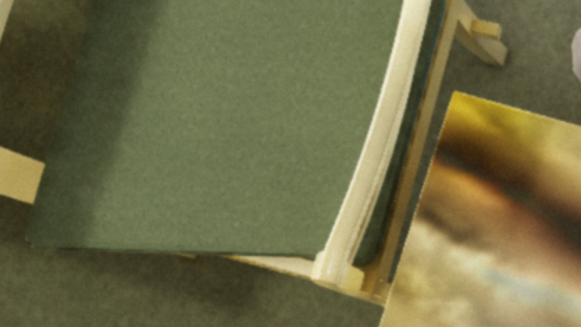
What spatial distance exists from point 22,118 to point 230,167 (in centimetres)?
68.6

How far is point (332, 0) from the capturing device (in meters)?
1.892

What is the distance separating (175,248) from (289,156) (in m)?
0.177

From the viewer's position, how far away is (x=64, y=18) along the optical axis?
2.489 meters

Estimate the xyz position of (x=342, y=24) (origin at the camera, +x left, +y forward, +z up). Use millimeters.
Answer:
(-63, 1885, 168)

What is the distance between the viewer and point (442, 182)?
1582 mm

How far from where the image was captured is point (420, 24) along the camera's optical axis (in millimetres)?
1419

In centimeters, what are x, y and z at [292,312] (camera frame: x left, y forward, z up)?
(-0.3, 232.4, -22.0)

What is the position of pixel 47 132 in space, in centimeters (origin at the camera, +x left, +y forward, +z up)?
(37.8, 246.6, 4.8)

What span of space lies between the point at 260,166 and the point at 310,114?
8.6cm

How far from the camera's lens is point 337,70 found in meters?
1.877

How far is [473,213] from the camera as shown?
61.77 inches

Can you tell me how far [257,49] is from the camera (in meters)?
1.907

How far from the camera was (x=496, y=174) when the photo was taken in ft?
5.147

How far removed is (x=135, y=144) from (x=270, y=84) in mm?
183

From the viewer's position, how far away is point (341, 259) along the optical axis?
1403 mm

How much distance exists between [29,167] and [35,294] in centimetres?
39.3

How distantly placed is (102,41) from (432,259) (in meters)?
0.595

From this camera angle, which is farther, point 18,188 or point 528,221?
point 18,188
